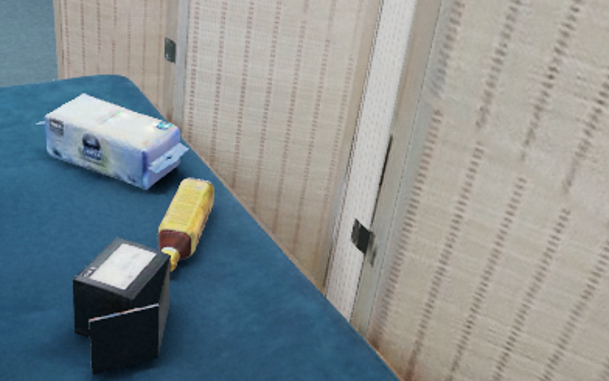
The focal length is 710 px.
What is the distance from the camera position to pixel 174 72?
5.320 feet

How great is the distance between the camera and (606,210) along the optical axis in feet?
2.85

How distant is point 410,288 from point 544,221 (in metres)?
0.23

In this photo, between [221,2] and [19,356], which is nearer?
[19,356]

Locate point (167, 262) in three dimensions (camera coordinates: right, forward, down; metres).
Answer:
(-0.187, 0.986, 0.098)

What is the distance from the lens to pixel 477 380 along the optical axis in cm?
107.6

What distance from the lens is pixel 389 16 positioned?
1.14 meters

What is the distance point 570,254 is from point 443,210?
17.6 centimetres

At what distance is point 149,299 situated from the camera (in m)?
0.96

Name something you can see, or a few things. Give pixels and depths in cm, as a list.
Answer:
- black box [114,324]: 89.3 cm
- yellow drink bottle [199,201]: 117.4 cm

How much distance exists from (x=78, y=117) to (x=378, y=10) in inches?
22.32

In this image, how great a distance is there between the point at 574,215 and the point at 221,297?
20.44 inches

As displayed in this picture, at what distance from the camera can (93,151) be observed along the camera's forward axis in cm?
127.3

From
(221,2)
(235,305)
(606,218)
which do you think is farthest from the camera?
(221,2)

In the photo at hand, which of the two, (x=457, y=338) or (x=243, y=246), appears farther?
(x=243, y=246)

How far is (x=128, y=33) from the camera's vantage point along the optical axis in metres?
1.70

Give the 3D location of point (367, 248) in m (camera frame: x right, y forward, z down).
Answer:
(0.093, 1.041, 0.084)

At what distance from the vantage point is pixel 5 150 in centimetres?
133.1
